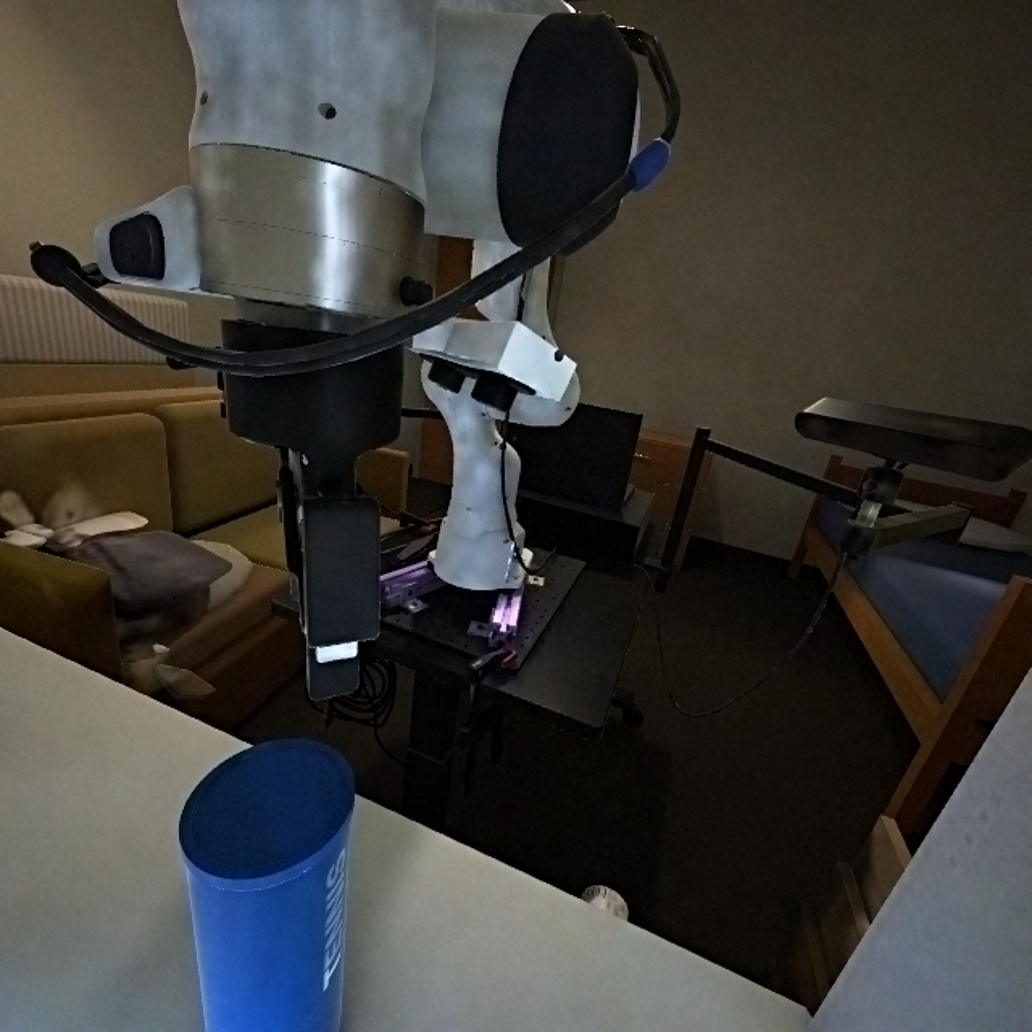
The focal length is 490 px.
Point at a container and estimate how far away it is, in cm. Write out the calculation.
Location: (299, 923)
Endpoints: (193, 925), (344, 925)
Size in pixels = 344 - 193 = 151 px
Physical size ≈ 7.4 cm
Distance = focal length × physical size / size in pixels = 490 × 7.4 / 151 = 24.0 cm
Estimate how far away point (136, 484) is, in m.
1.507
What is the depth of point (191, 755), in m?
0.492
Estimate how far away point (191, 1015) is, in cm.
31.6
